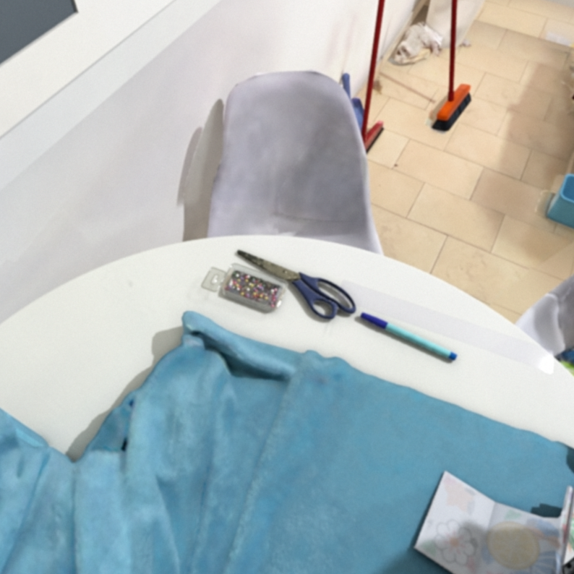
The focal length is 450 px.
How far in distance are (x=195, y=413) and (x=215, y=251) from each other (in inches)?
10.85

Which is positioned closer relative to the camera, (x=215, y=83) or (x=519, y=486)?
(x=519, y=486)

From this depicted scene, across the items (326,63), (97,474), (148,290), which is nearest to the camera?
(97,474)

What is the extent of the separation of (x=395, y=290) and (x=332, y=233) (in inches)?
18.99

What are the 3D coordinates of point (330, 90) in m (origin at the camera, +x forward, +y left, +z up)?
(0.965, -0.086, 0.399)

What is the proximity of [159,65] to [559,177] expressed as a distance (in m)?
1.855

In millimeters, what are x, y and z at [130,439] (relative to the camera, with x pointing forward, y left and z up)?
(481, 173, -168)

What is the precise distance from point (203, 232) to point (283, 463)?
2.475 ft

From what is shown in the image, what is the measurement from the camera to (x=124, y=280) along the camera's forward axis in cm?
66.3

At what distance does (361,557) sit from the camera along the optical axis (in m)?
0.488

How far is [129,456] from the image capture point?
0.472 meters

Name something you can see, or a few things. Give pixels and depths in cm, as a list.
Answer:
- navy handled scissors [309, 285]: 67.7 cm
- clear plastic ruler [514, 349]: 65.8 cm
- blue plastic tub [572, 205]: 178.6 cm

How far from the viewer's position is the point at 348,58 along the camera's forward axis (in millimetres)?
1761

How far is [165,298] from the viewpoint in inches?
25.68

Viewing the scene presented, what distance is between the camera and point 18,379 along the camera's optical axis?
1.856ft

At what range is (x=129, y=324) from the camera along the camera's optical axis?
0.624 meters

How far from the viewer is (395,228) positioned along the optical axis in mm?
1799

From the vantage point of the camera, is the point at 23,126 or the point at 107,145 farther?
the point at 107,145
